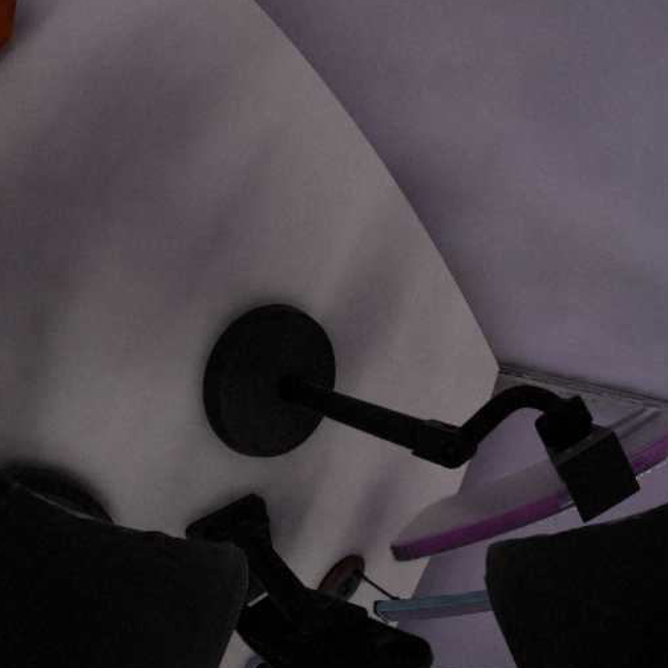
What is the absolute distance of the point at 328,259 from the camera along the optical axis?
0.937 ft

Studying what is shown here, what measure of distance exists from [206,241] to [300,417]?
14.3 centimetres

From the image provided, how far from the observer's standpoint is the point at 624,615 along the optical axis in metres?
0.02

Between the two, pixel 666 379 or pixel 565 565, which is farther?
pixel 666 379

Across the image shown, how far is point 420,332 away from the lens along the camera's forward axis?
41.8cm

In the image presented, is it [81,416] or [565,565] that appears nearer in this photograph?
[565,565]

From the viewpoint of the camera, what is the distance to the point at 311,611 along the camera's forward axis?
0.603ft

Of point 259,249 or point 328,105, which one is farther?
point 328,105

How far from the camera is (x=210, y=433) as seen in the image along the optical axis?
0.22m

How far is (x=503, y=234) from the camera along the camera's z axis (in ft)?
1.25

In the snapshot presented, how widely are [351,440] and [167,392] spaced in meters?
0.20

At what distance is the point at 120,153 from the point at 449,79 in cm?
24.4

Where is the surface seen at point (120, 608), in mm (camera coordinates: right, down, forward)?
(-29, 36, 31)

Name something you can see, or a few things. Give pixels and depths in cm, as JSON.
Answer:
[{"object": "black phone stand", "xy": [246, 384], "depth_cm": 21.9}]

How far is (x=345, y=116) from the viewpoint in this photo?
0.27m

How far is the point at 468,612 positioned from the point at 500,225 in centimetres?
46.5

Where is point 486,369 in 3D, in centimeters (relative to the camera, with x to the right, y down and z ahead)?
(30.1, 6.9, 65.1)

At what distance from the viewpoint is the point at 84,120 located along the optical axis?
0.13 metres
